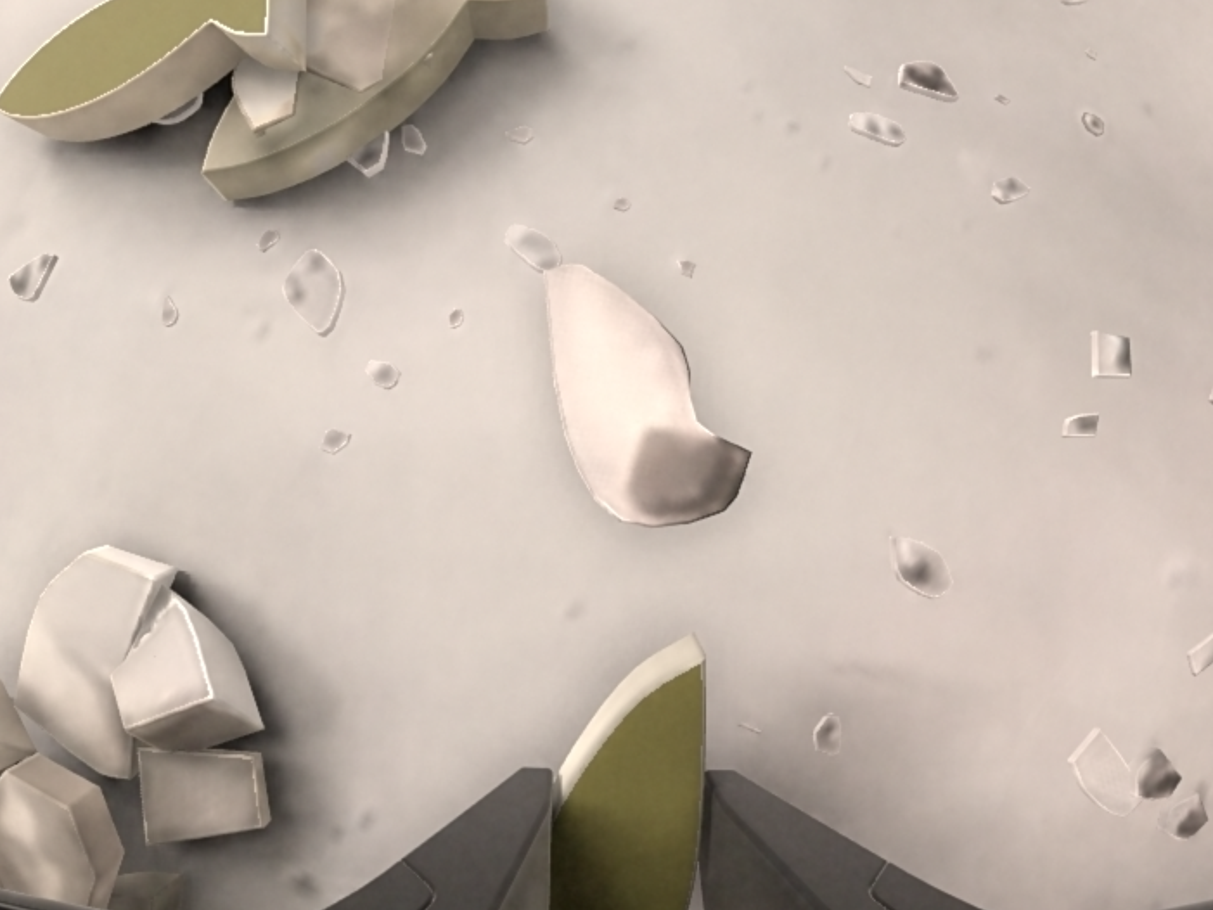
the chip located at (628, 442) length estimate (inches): 1.6
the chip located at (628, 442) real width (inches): 0.8
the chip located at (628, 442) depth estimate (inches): 4.7
